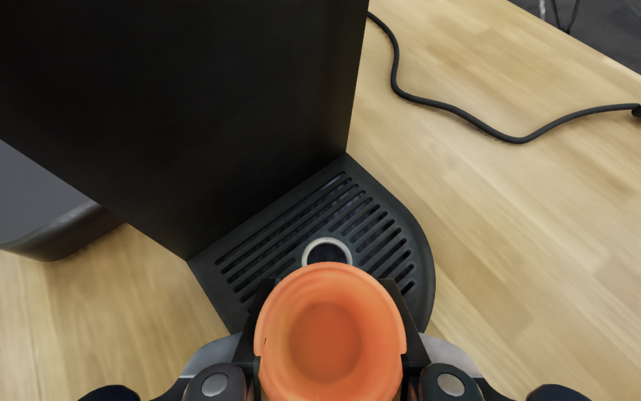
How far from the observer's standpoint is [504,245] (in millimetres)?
188

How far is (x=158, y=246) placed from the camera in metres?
0.184

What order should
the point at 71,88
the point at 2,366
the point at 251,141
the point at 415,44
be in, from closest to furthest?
1. the point at 71,88
2. the point at 251,141
3. the point at 2,366
4. the point at 415,44

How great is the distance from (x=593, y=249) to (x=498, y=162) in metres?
0.085

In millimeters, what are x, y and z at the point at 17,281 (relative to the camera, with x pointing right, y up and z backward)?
(-191, -51, -172)

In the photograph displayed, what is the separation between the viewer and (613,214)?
0.660 ft

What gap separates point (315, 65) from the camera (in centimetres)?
11.1

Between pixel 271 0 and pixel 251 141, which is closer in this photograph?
pixel 271 0

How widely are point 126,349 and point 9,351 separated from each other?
0.213 ft

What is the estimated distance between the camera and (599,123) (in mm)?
244

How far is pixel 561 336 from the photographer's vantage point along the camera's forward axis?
162 millimetres

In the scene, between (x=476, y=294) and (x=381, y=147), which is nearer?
(x=476, y=294)

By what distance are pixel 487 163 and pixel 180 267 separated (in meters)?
0.242

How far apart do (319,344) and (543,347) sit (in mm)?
143

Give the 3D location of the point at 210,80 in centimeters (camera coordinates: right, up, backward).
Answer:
(-3.4, 3.8, -8.5)

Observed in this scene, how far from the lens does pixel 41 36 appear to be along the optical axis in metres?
0.055

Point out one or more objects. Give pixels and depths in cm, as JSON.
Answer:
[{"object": "orange plastic cup", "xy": [345, 353], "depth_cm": 10.7}, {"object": "black power cord", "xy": [429, 102], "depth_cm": 24.4}]

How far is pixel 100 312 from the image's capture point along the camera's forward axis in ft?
0.537
